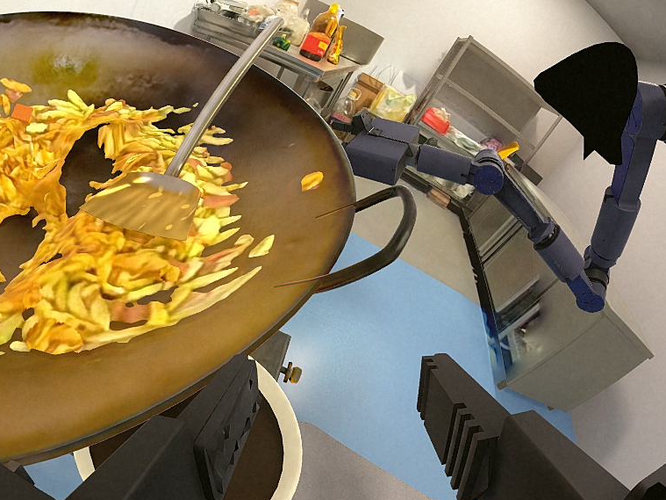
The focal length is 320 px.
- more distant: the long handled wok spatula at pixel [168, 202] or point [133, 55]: point [133, 55]
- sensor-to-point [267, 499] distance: 18.5 cm
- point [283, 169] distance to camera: 34.4 cm
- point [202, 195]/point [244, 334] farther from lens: point [202, 195]
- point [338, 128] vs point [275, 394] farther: point [338, 128]
